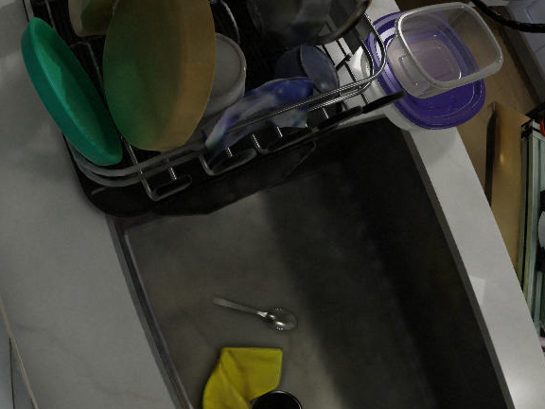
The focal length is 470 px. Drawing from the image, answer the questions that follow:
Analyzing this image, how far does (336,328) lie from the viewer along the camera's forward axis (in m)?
0.772

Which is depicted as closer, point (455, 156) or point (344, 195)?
point (455, 156)

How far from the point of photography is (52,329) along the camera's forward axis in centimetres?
45.5

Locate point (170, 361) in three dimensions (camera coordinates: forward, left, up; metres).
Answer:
(0.696, 0.162, -0.240)

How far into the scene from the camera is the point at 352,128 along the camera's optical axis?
2.176 ft

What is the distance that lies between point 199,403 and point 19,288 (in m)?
0.356

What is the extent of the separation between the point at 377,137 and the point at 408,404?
1.545 ft

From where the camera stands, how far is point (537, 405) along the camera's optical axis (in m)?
0.564

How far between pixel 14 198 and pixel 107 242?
0.398ft

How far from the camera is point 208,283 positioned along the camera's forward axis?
74.3cm

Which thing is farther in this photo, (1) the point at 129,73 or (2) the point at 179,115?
(1) the point at 129,73

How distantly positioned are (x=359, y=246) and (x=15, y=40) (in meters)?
0.635

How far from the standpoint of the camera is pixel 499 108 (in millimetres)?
945

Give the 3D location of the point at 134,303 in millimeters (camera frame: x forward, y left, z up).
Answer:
(499, 153, -107)

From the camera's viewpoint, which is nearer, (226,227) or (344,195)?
(226,227)

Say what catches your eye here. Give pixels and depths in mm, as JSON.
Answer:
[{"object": "teal plate", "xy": [68, 94], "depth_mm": 389}, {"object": "tan round disc", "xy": [157, 85], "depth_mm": 363}, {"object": "yellow rubber glove", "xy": [258, 364], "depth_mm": 715}]

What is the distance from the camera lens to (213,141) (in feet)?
1.318

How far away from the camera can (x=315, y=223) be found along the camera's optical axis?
81.2 cm
